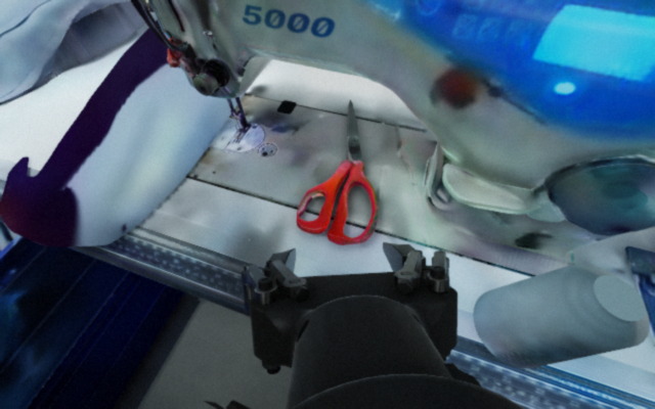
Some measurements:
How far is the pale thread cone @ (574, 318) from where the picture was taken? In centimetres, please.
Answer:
15.1 centimetres from the camera.
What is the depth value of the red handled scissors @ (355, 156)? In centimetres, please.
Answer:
Somewhere near 34.1 centimetres.
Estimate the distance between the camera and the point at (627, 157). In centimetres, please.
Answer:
That's 15.2 centimetres.
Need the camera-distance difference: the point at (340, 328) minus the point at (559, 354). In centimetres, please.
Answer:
Estimated -9.8 centimetres.
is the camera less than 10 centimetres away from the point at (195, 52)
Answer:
nope
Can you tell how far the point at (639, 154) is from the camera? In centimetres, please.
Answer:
Looks like 15.0 centimetres.
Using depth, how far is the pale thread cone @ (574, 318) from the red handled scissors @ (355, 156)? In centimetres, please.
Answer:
25.1 centimetres
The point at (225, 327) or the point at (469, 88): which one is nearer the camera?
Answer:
That would be the point at (469, 88).
